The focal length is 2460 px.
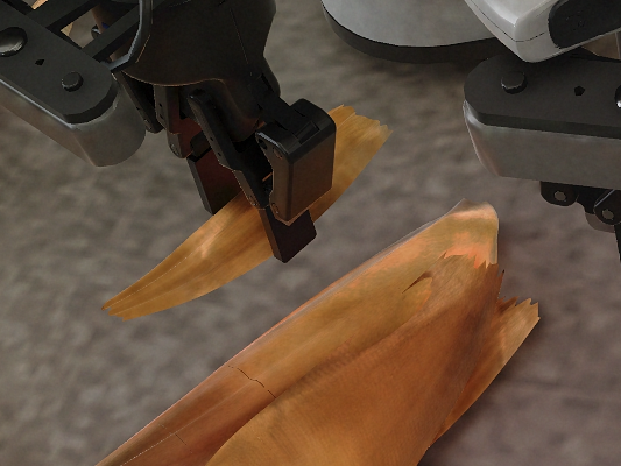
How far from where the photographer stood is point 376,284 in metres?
1.19

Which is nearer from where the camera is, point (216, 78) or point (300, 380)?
point (216, 78)

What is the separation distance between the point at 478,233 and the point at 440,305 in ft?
0.16

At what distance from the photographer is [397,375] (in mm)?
1154

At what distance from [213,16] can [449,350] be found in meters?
0.24

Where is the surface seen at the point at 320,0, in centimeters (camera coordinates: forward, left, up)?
(136.4, -0.6, 12.9)

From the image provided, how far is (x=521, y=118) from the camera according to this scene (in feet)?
2.59

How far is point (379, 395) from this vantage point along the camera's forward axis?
114.9cm

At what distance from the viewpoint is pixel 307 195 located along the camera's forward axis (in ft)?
3.49

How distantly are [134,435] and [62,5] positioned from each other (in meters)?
0.26

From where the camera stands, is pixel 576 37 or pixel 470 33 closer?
pixel 576 37

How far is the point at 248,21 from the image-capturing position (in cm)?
101.8

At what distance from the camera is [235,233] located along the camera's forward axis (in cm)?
113.0

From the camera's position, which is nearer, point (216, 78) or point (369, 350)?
point (216, 78)

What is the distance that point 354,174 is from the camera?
1.14m

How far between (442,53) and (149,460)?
298 mm

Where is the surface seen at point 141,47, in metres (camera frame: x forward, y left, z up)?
(0.946, 0.065, 0.071)
